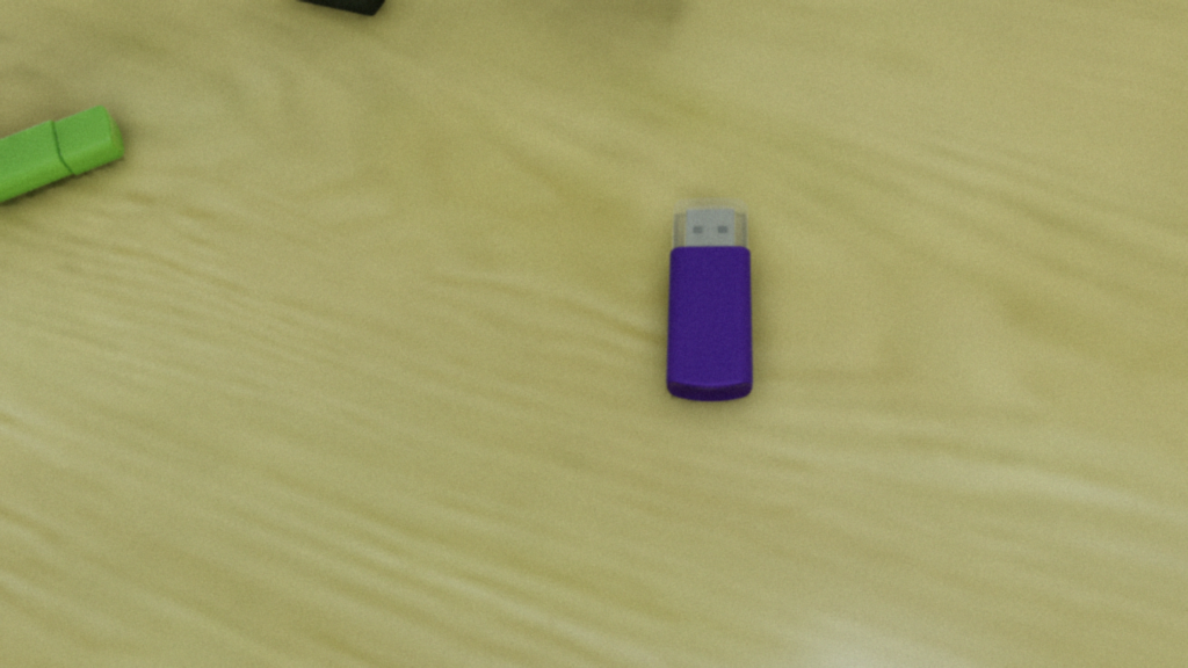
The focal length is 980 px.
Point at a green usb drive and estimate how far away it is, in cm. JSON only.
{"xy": [19, 162], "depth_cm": 27.3}
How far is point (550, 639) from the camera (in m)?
0.201
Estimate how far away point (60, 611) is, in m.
0.215
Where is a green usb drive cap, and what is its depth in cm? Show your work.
Position in the image: (81, 131)
Edge pixels: (60, 150), (118, 128)
Span in pixels = √((118 − 60)² + (150 − 128)²) = 62 px
Actual span ≈ 1.7 cm
Depth = focal length × actual span ÷ span in pixels = 980 × 1.7 ÷ 62 = 26.9 cm
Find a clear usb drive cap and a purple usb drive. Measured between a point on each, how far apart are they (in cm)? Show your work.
Clear usb drive cap: pixel (725, 212), depth ≈ 24.1 cm
Purple usb drive: pixel (723, 275), depth ≈ 23.1 cm
Offset across the image ≈ 1.6 cm
Depth offset = 24.1 − 23.1 = 1.0 cm
Distance = √(offset across the image² + depth offset²) = √(1.6² + 1.0²) = 1.9 cm
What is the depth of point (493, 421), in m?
0.228
